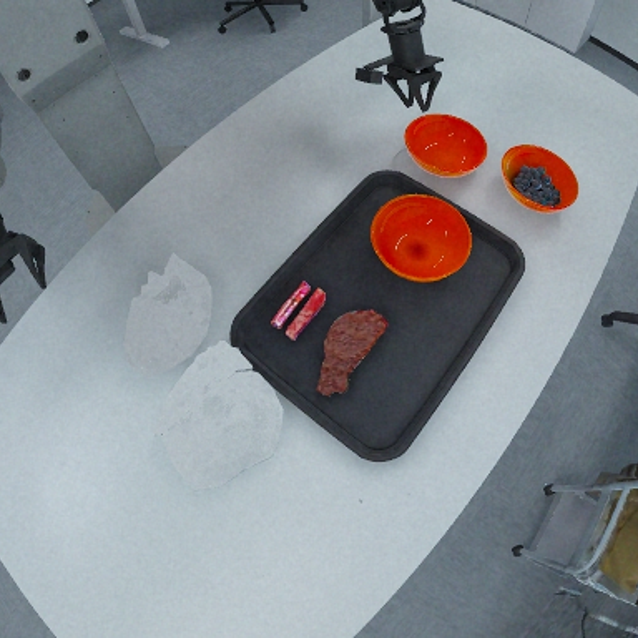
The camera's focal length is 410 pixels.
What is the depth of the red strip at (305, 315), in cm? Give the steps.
Actual size ≈ 8.2 cm
Edges: (290, 336), (323, 292)
Apparent size = √((323 - 290)² + (336 - 292)²) = 55 px
Distance from the camera = focal length · actual size / apparent size = 410 · 8.2 / 55 = 61.1 cm
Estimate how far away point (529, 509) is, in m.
1.19
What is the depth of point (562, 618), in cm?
102.5
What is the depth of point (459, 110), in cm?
78.5
